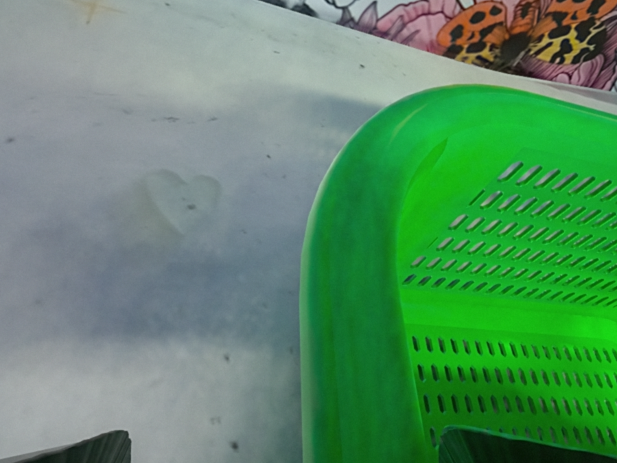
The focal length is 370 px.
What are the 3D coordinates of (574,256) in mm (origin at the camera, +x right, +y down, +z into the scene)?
(109, 10, 165)

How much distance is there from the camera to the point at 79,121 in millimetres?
161

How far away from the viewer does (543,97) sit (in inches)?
4.30

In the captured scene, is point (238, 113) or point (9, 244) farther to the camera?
point (238, 113)

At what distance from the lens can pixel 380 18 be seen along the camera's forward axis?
30.6cm

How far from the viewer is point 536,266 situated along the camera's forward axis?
0.168 meters

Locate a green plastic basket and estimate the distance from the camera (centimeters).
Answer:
(378, 396), 5.1 centimeters

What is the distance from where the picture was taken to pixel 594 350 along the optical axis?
0.685 ft

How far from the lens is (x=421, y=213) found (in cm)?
12.3

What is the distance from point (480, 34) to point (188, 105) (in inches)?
10.87

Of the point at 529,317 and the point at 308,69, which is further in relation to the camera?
the point at 308,69

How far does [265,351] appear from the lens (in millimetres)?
147

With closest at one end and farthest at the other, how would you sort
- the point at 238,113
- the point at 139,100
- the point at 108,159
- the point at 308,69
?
the point at 108,159, the point at 139,100, the point at 238,113, the point at 308,69

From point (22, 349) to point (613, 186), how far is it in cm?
20.4

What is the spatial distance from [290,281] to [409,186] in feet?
0.315

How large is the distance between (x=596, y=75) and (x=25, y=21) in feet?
1.563

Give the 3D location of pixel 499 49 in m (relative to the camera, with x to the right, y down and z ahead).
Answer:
(0.171, -0.166, 0.344)

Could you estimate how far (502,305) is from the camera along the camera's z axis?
0.191m
